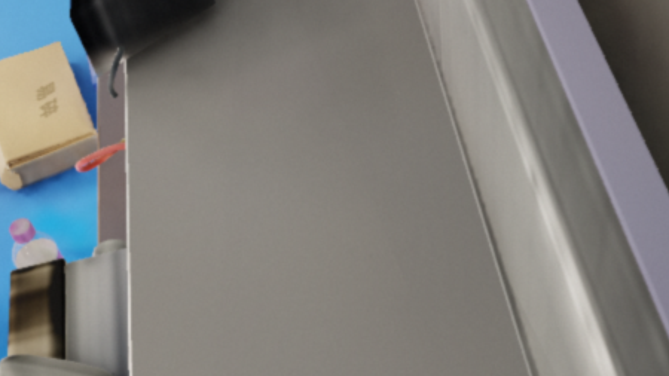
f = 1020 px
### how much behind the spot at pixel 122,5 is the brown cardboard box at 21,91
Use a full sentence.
The range offset of the brown cardboard box at 21,91 beyond the spot at pixel 122,5 is 95.4 centimeters.

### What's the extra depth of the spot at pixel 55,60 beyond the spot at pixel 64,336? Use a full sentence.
Depth-wise, the spot at pixel 55,60 exceeds the spot at pixel 64,336 by 96.9 centimeters.

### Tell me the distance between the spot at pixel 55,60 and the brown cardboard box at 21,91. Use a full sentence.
Between the spot at pixel 55,60 and the brown cardboard box at 21,91, the distance is 8.8 centimeters.

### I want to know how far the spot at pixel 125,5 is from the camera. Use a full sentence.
Measured from the camera, the spot at pixel 125,5 is 75.0 centimeters away.

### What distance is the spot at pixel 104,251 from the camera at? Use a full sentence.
The estimated depth of the spot at pixel 104,251 from the camera is 85.3 centimeters.

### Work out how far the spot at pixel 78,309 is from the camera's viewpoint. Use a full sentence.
The distance from the camera to the spot at pixel 78,309 is 79.8 centimeters.

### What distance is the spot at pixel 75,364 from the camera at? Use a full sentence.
Measured from the camera, the spot at pixel 75,364 is 74.8 centimeters away.

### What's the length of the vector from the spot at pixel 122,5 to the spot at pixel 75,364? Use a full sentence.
The vector from the spot at pixel 122,5 to the spot at pixel 75,364 has a length of 27.0 centimeters.

